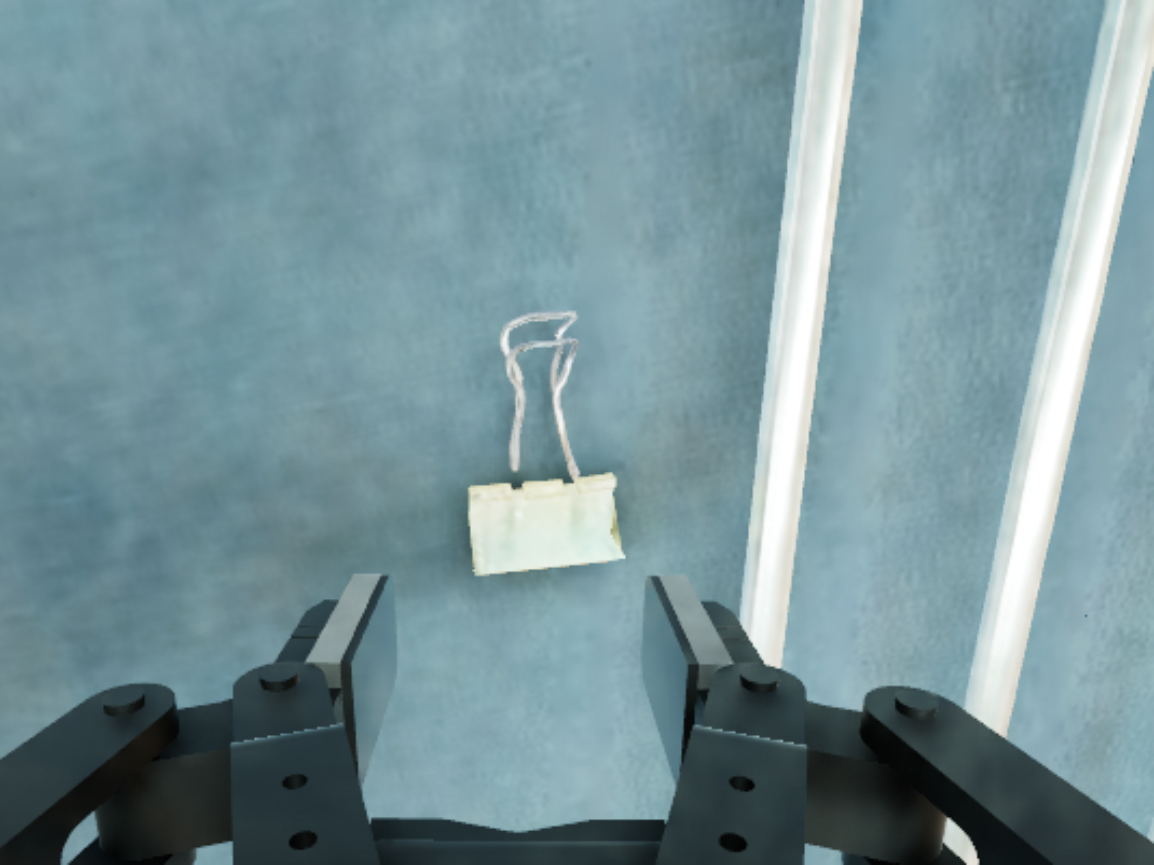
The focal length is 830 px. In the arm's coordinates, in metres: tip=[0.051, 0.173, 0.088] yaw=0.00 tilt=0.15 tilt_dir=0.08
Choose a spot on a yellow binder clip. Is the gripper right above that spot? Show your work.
Yellow binder clip: at (548, 540)
Spot straight below the gripper: (498, 569)
Error right in the image ≈ 0.012 m
Error up in the image ≈ 0.005 m
Image right, in the arm's axes = (cos(yaw), sin(yaw)) = (cos(0.00), sin(0.00)) = (1.000, 0.000)
Image up, in the arm's axes = (-sin(yaw), cos(yaw)) = (0.000, 1.000)
Move = error right · image right + error up · image up = 0.012 · (1.000, 0.000) + 0.005 · (0.000, 1.000) = (0.012, 0.005) m
Goal = tip + move = (0.051, 0.173) + (0.012, 0.005) = (0.063, 0.178) m
Distance to move = √(0.012² + 0.005²) = 0.013 m
Lined up (within 0.02 m)? 0.013 < 0.02, so yes
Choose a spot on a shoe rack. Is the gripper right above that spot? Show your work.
Shoe rack: at (1001, 648)
Spot straight below the gripper: (498, 569)
Error right in the image ≈ 0.110 m
Error up in the image ≈ -0.017 m
Image right, in the arm's axes = (cos(yaw), sin(yaw)) = (cos(0.00), sin(0.00)) = (1.000, 0.000)
Image up, in the arm's axes = (-sin(yaw), cos(yaw)) = (0.000, 1.000)
Move = error right · image right + error up · image up = 0.110 · (1.000, 0.000) + (-0.017) · (0.000, 1.000) = (0.110, -0.017) m
Goal = tip + move = (0.051, 0.173) + (0.110, -0.017) = (0.161, 0.156) m
Distance to move = √(0.110² + (-0.017)²) = 0.111 m
Lined up (within 0.02 m)? 0.111 ≥ 0.02, so no
